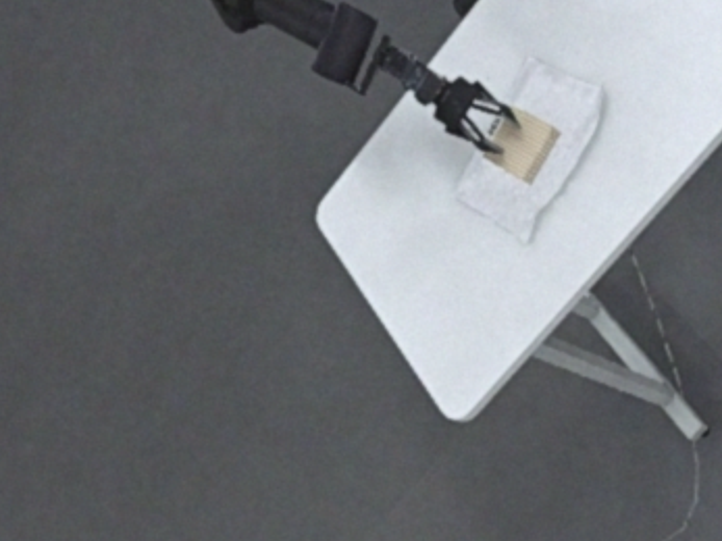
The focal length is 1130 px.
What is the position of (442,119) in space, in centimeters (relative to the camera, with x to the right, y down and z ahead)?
(13.0, -24.1, 181.5)

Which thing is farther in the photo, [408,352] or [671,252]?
[671,252]

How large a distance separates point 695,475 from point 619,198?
2.916 ft

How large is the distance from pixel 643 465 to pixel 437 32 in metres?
1.498

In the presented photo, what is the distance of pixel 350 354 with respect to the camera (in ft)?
10.486

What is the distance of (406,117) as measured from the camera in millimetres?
2109

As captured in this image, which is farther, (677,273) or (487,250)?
(677,273)

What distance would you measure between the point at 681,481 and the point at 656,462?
7.6cm

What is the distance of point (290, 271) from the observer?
3.489 metres

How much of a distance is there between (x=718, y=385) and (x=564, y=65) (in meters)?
0.882

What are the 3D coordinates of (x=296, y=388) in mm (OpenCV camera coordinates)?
(-187, 343, 3313)

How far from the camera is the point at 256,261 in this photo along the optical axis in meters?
3.618

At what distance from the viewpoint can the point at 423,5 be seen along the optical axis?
11.228ft

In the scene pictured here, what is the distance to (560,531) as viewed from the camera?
8.327 ft

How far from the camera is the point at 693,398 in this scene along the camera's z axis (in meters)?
2.401

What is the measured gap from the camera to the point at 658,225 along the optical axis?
8.530 feet

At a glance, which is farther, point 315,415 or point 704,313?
point 315,415
